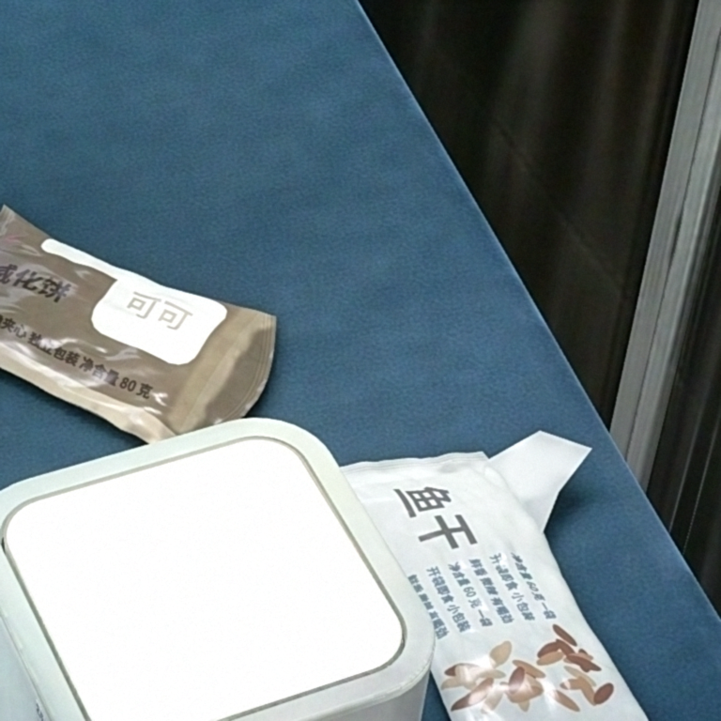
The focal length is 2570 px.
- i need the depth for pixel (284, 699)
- about 89.1 cm
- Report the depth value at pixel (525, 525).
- about 116.2 cm
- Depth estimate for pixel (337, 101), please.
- about 139.6 cm
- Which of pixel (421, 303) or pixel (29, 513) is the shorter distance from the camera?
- pixel (29, 513)
